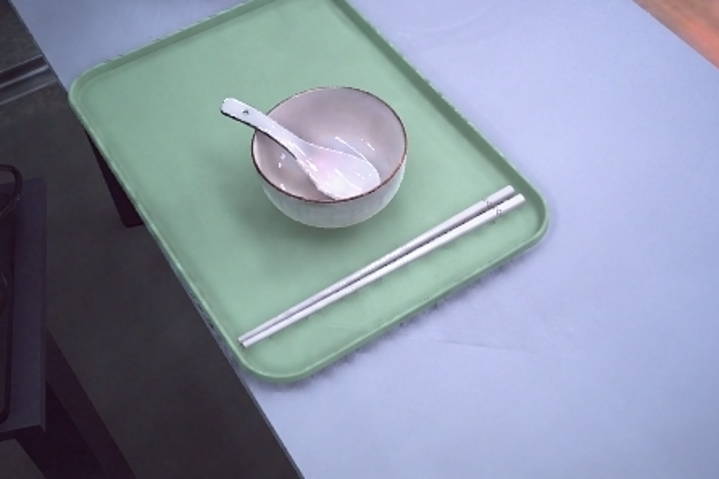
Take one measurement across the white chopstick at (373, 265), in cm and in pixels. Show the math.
Actual span: about 24.3 cm
Edge pixels: (238, 341), (513, 188)
Span in pixels = sqrt((513 - 238)^2 + (341 - 188)^2) = 315 px
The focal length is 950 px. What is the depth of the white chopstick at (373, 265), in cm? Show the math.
Distance from the camera = focal length * actual span / span in pixels = 950 * 24.3 / 315 = 73.3 cm
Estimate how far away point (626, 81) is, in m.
0.844
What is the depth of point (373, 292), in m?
0.704
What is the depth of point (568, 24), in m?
0.891
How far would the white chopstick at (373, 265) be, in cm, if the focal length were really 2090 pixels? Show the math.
Distance from the camera = focal length * actual span / span in pixels = 2090 * 24.3 / 315 = 161.2 cm
